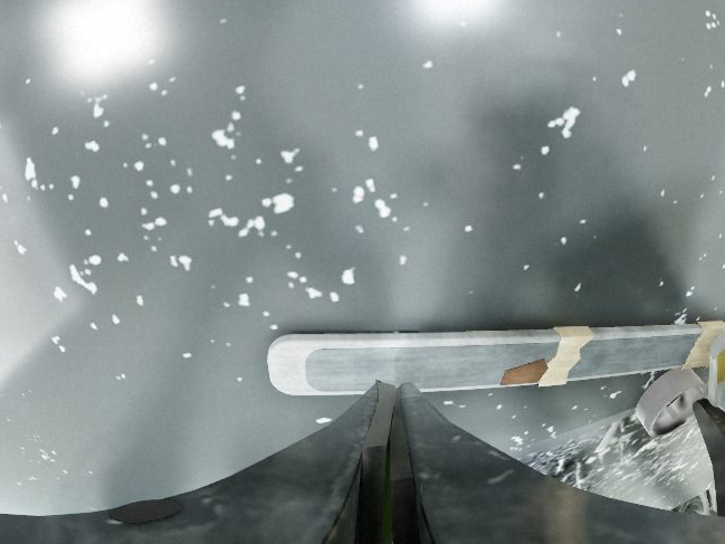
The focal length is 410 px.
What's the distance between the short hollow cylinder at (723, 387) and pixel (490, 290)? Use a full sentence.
Going straight from the short hollow cylinder at (723, 387) to pixel (490, 290) covers 4.9 in.
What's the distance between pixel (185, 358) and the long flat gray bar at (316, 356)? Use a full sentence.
Going straight from pixel (185, 358) to the long flat gray bar at (316, 356) covers 1.5 in.
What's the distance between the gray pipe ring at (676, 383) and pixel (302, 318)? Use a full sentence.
Going straight from the gray pipe ring at (676, 383) to pixel (302, 318) covers 5.7 in.
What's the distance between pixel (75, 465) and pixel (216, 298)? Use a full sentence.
Going straight from pixel (75, 465) to pixel (216, 298) covers 4.7 in.
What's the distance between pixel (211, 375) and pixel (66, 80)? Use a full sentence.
Going straight from pixel (211, 375) to pixel (66, 80) covers 3.4 in.
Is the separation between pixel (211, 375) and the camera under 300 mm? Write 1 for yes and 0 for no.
1
